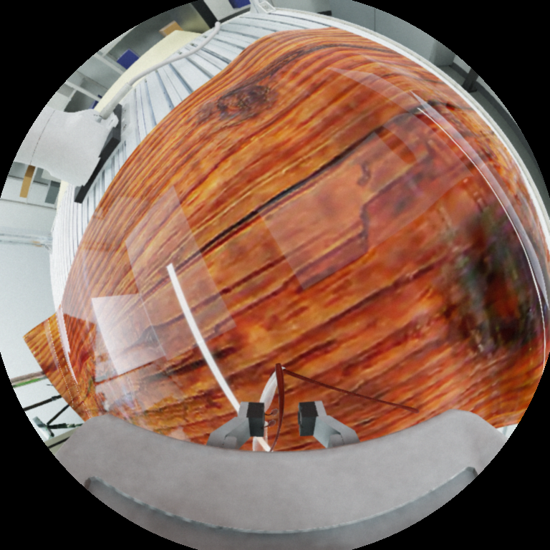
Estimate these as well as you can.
**Question:** Depth of the glasses at pixel x=278, y=374 from the viewer?
**Answer:** 10.8 cm

**Question:** Depth of the spot at x=392, y=422 from the viewer?
**Answer:** 12.2 cm

**Question:** I need to know: is the spot at x=195, y=264 nearer the camera than the spot at x=98, y=298 is? (yes/no)
**Answer:** yes

**Question:** in the picture how much farther away the spot at x=162, y=367 is than the spot at x=425, y=112
**Answer:** 11.0 cm

